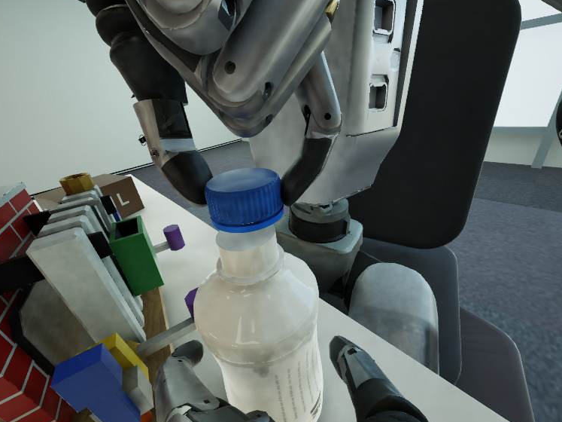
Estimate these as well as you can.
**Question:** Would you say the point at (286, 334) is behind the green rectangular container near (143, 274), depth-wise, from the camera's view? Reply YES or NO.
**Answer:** NO

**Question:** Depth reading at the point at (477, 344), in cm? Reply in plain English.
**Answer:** The point at (477, 344) is at a depth of 40.4 centimetres.

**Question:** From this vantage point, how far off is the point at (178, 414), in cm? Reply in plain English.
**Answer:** In camera coordinates, the point at (178, 414) has a depth of 6.5 centimetres.

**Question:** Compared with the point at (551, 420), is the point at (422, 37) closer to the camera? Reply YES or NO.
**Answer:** YES

